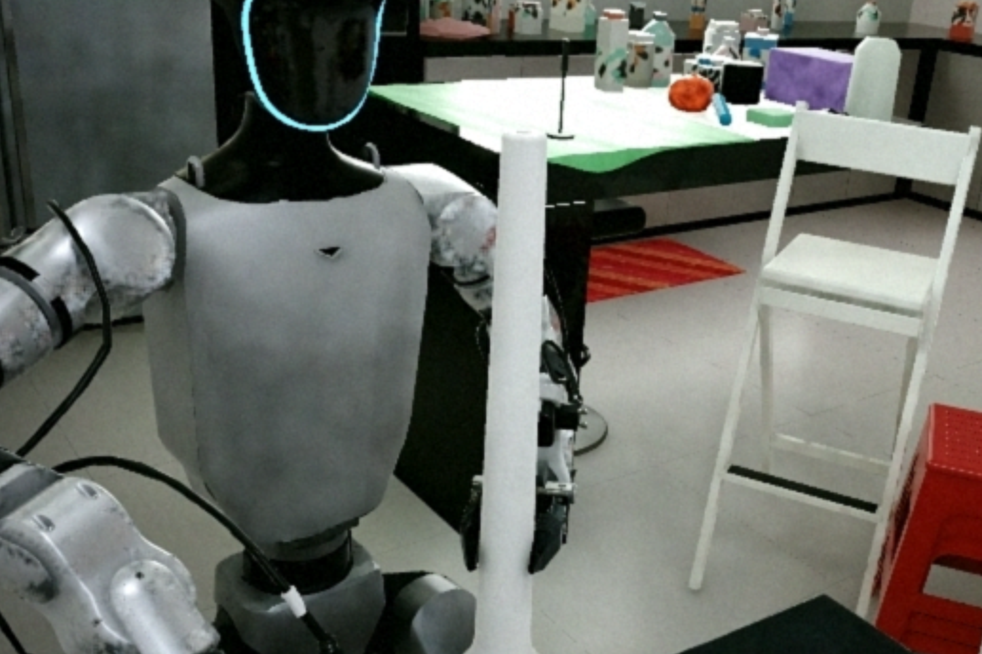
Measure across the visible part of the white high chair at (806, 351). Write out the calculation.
Real size ≈ 36.2 cm
Edges: (744, 337), (922, 377)
Size in pixels = √((922 - 744)² + (377 - 337)²) = 182 px
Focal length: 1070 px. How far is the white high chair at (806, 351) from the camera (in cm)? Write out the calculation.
Depth = focal length × real size / size in pixels = 1070 × 36.2 / 182 = 212.8 cm
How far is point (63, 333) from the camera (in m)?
0.67
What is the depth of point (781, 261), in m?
2.18
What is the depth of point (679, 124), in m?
2.40
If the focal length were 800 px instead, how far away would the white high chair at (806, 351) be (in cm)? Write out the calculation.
Depth = focal length × real size / size in pixels = 800 × 36.2 / 182 = 159.1 cm
